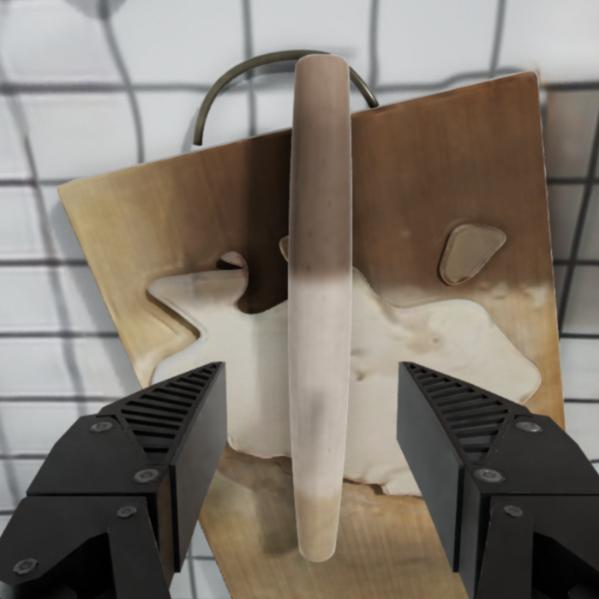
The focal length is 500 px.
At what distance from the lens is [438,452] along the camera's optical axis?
11.8 centimetres

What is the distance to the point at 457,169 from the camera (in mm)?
200

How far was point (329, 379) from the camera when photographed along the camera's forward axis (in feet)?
0.663

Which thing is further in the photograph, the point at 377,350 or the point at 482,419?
the point at 377,350

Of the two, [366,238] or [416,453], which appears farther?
[366,238]

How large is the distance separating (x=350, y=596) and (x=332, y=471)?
12.2 cm

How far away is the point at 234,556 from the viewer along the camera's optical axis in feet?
0.930

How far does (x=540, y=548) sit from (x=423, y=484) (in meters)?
0.054

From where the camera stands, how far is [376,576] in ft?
0.944

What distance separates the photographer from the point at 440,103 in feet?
0.626

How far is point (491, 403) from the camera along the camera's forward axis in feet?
0.435

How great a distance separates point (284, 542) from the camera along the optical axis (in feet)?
0.915

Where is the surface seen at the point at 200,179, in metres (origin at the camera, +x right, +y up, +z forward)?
(-0.040, 0.049, 0.204)

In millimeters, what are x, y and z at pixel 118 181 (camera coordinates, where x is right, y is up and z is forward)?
(-74, 48, 204)

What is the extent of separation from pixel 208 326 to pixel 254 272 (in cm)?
3.2

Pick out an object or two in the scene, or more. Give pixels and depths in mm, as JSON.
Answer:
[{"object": "wooden rolling pin", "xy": [319, 251], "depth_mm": 182}, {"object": "dough scrap", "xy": [464, 245], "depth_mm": 209}, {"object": "wooden board", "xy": [497, 164], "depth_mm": 199}]

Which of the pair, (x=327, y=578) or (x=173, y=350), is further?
(x=327, y=578)

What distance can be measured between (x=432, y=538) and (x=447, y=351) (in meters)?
0.118
